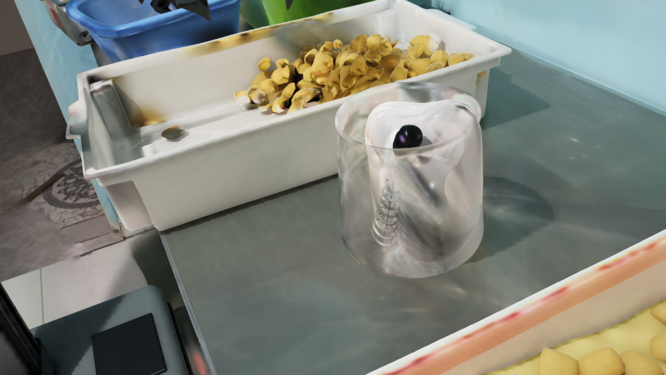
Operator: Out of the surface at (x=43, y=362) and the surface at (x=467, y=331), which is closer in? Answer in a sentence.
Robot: When the surface at (x=43, y=362) and the surface at (x=467, y=331) are compared by distance to the camera, the closer is the surface at (x=467, y=331).
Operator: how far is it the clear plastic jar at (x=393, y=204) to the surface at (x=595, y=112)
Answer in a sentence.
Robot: From the clear plastic jar at (x=393, y=204) to the surface at (x=595, y=112) it is 15.4 in.
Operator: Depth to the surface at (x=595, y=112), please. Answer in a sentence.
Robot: Along the camera's viewing axis, the surface at (x=595, y=112) is 28.3 in out.
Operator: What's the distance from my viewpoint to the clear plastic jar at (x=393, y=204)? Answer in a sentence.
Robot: From the viewpoint of this photo, the clear plastic jar at (x=393, y=204) is 18.6 in away.
